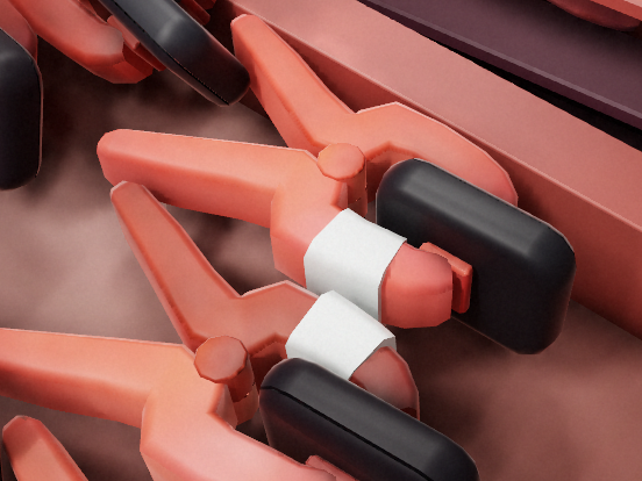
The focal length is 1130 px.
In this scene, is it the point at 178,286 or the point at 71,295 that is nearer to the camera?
the point at 178,286

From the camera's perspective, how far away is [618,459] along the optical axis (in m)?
0.223

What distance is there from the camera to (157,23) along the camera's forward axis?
23.0cm

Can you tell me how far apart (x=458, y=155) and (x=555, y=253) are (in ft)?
0.111

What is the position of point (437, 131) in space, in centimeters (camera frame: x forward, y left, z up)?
(22.6, -2.3, 2.2)

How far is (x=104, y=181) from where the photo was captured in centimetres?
26.2

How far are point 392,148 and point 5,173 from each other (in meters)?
0.081

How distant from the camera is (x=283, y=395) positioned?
185 mm

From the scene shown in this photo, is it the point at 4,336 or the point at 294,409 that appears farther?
the point at 4,336

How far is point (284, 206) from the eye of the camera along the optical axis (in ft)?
0.715

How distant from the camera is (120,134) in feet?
0.760

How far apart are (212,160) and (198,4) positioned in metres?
0.046

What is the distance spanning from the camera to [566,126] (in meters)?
0.233

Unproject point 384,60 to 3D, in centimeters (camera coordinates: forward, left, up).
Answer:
(24.4, -1.4, 3.9)

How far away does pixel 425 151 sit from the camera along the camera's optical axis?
0.224 metres

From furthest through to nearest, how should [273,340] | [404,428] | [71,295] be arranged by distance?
1. [71,295]
2. [273,340]
3. [404,428]

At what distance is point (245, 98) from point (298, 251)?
0.071m

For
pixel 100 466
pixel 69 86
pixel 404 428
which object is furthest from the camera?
pixel 69 86

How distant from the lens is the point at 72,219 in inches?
10.10

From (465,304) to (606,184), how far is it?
0.127 ft

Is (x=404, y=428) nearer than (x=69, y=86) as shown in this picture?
Yes

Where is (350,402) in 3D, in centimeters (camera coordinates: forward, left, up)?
(18.1, -0.5, -2.6)

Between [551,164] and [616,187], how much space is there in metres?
0.014
